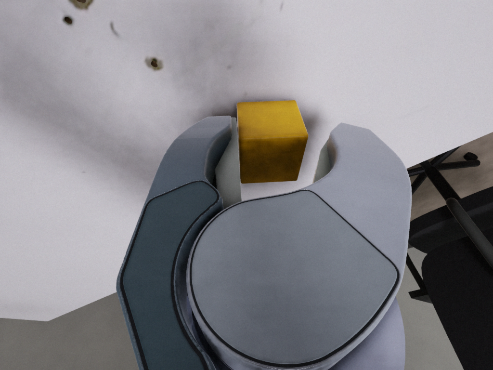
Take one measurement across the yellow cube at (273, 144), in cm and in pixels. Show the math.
Actual size ~ 5.5 cm
Opposite edges: (271, 101), (275, 182)
Size in pixels = sqrt((275 - 271)**2 + (182 - 101)**2) = 81 px
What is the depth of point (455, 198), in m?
1.066
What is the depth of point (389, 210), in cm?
6.4
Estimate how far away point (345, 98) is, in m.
0.159
